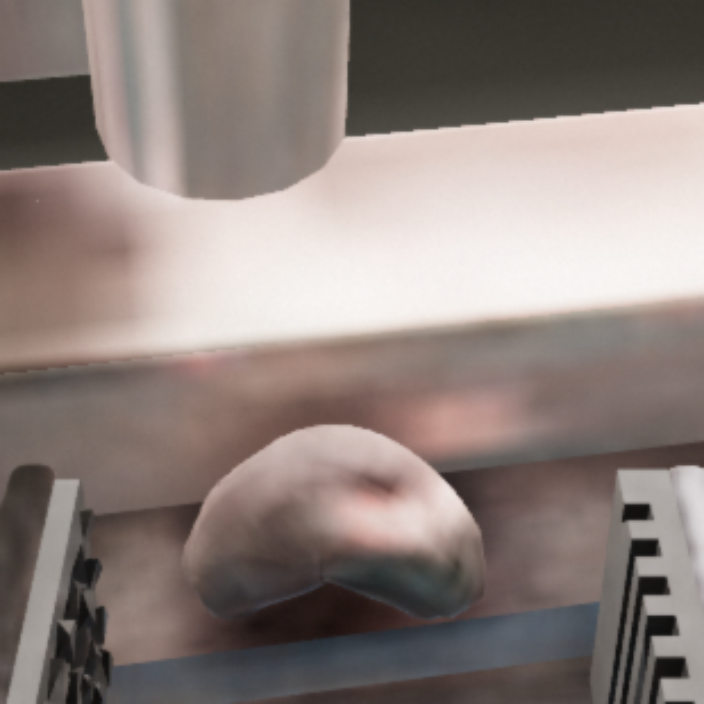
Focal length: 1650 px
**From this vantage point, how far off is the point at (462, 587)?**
149 mm

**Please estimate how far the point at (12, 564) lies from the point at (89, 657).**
15 mm

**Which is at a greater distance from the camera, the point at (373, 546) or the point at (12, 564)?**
the point at (373, 546)

